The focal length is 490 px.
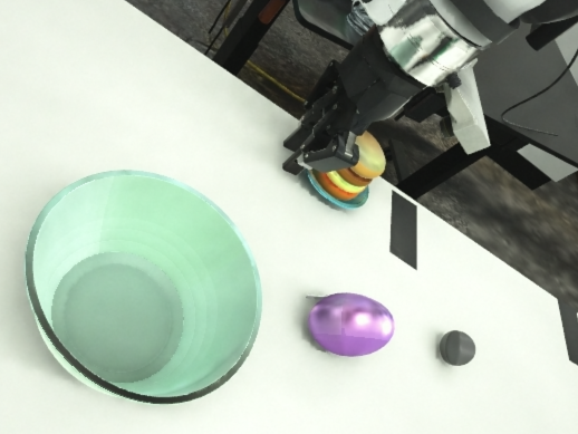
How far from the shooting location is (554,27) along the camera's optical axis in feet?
2.139

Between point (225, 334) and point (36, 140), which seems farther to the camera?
point (36, 140)

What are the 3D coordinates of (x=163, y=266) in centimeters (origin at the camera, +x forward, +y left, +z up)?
(40.1, 10.4, -4.1)

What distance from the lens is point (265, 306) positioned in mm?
459

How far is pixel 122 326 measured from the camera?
364 millimetres

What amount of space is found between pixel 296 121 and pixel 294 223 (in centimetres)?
15.5

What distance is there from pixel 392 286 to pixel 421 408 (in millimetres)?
138

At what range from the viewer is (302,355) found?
45.9 cm

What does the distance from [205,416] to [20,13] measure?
15.63 inches

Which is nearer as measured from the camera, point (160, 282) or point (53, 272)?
point (53, 272)

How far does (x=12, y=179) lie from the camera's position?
369 millimetres

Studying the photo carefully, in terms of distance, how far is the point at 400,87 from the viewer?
0.451 m

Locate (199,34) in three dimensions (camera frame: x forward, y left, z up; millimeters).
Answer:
(1897, 344, 692)

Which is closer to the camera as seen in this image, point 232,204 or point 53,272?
point 53,272

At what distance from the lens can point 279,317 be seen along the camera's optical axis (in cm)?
46.4

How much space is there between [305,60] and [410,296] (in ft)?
6.030

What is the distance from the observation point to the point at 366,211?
0.625 metres
